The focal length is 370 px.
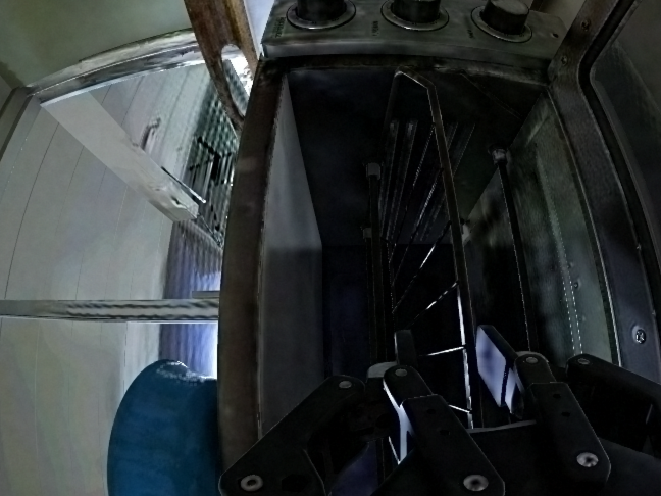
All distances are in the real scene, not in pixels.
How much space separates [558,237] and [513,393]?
0.126m

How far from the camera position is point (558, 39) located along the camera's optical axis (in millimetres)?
193

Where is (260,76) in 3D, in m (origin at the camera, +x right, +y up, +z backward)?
(-0.044, 0.101, -0.198)

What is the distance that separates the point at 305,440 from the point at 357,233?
344 millimetres

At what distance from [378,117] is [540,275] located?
0.156 meters

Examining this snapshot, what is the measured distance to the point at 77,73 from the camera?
1013 mm

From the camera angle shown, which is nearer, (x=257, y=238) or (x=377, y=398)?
(x=377, y=398)

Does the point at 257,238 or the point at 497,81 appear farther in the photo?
the point at 497,81

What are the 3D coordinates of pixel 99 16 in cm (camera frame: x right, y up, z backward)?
(-74.1, 70.6, -82.3)

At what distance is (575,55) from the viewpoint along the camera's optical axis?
0.508 feet

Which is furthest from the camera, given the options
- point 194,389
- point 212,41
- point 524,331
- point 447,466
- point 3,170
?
point 3,170

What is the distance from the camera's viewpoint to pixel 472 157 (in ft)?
0.901

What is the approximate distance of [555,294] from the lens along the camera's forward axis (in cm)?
20.0

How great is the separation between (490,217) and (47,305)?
936 mm

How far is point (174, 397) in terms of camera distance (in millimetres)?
137

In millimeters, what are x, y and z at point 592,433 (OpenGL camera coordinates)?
(59, -42, -60)

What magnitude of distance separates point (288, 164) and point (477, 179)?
0.177 metres

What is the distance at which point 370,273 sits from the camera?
1.235 ft

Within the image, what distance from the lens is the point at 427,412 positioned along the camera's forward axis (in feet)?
0.271

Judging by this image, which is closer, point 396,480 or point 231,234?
point 396,480

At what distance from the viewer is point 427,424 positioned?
0.253 feet

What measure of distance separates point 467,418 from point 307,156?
0.326 m

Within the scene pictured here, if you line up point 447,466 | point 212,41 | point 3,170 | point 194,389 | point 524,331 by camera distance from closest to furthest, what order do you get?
1. point 447,466
2. point 194,389
3. point 524,331
4. point 212,41
5. point 3,170
